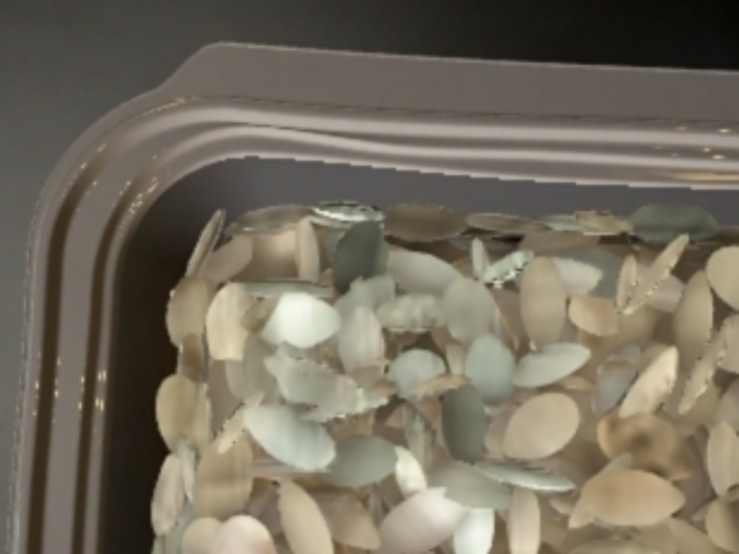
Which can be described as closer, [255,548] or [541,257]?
[255,548]

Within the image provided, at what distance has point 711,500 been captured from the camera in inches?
7.13

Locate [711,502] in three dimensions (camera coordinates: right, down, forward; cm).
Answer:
(5.7, 3.8, 18.1)

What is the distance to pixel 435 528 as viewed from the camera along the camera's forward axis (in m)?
0.19

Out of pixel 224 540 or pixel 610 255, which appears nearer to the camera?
pixel 224 540

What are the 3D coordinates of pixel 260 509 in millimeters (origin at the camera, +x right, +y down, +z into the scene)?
(-21, 44, 197)

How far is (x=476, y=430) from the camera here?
0.635 feet

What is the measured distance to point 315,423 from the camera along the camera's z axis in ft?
0.59

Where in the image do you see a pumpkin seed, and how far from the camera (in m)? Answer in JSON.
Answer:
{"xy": [668, 461], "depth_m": 0.184}

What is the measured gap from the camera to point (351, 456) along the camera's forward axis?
0.19m

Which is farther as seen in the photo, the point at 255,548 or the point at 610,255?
the point at 610,255

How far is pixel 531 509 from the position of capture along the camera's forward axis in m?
0.19

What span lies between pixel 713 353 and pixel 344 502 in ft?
0.23

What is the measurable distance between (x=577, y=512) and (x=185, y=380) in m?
0.07

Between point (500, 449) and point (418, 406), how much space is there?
0.02 metres

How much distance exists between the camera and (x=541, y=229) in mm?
196

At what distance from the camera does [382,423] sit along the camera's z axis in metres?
0.20
